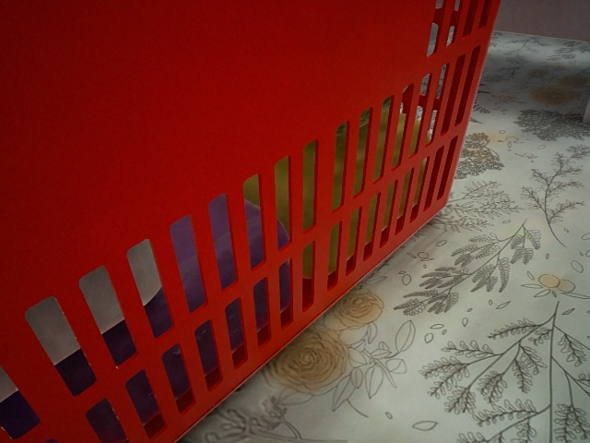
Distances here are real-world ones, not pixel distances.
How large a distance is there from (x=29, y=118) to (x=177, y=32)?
41 millimetres

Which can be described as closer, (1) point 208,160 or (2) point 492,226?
(1) point 208,160

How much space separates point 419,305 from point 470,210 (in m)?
0.094

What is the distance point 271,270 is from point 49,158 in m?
0.106

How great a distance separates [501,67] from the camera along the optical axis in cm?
52.0

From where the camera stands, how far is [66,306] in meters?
0.135

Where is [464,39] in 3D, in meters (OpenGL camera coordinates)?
(0.079, 0.085, -0.236)

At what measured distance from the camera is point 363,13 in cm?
17.4

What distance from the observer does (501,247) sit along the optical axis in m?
0.295

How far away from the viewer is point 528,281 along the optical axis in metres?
0.271

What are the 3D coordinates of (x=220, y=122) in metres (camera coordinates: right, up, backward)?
(-0.022, 0.029, -0.147)

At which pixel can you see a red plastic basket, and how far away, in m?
(131, 146), 0.128 m

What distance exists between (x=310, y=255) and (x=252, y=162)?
0.318 feet

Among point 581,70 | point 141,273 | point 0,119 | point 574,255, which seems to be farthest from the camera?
point 581,70

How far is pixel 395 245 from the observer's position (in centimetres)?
28.5

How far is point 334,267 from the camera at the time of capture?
26.2cm

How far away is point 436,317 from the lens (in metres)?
0.256

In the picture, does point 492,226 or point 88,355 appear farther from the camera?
point 492,226
